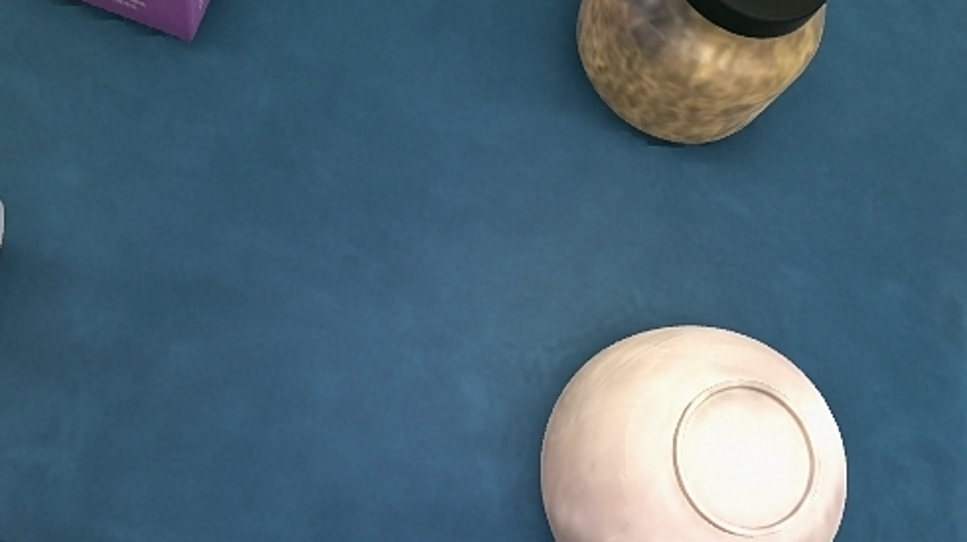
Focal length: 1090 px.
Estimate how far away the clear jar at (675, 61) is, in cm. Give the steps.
Actual size ≈ 8.9 cm
Endpoints: (578, 46), (795, 80)
Size in the image = √((795 - 578)² + (80 - 46)²) = 220 px
Distance = focal length × actual size / size in the image = 1090 × 8.9 / 220 = 44.1 cm
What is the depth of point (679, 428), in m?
0.365
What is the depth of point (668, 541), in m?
0.364
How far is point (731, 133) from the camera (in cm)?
46.1
